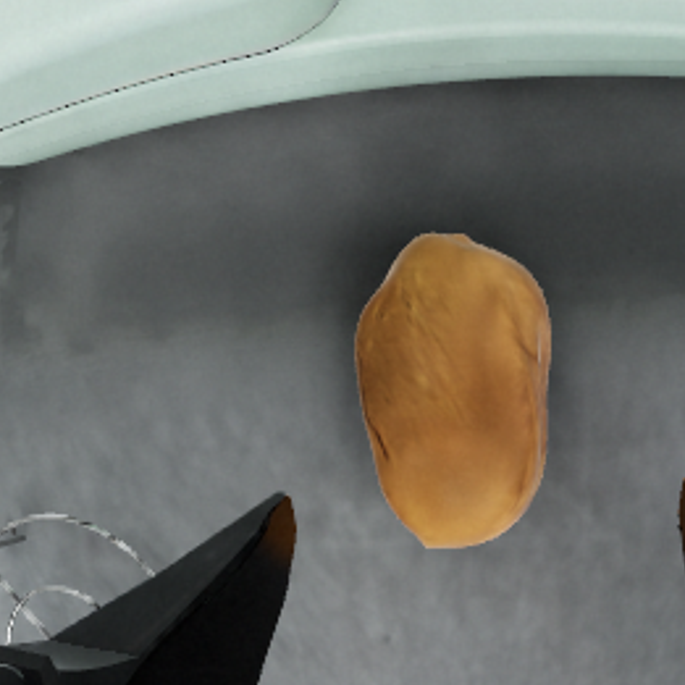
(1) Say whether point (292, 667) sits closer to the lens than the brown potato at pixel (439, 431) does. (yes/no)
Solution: No
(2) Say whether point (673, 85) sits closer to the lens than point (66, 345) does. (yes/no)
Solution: Yes
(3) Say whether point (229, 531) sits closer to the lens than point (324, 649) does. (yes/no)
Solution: Yes
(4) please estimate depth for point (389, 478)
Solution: Approximately 17.4 cm.
